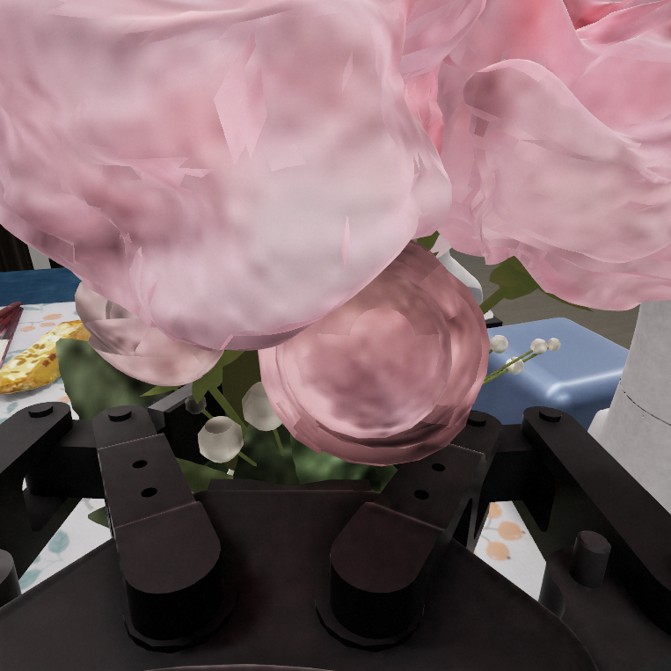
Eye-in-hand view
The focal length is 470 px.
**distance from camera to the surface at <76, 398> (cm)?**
~12.7cm.

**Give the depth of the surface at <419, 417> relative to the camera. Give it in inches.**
~3.1in.

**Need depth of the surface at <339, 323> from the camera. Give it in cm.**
~7.4cm.

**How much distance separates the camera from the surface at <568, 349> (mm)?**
~678mm.

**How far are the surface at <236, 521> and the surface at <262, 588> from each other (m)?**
~0.015m.

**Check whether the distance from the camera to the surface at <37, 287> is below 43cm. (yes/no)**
No.

